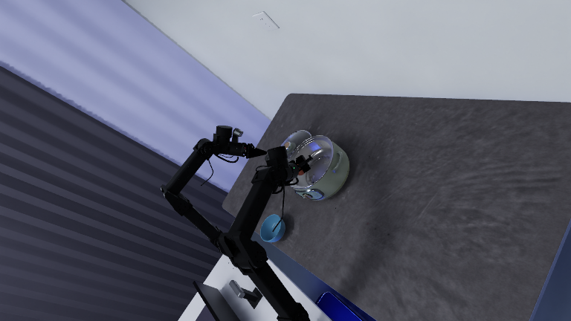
At what distance from the camera does the spot at pixel (380, 170) appear (m)? Answer in JSON. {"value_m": 1.18}
At what distance from the camera does the spot at pixel (220, 265) appear (m)? Answer in JSON. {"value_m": 1.53}
At what distance from the camera does the spot at pixel (103, 157) appear (m)? Answer in JSON. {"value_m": 2.03}
At what distance from the camera does the spot at pixel (296, 300) appear (m)? Answer in JSON. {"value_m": 1.15}
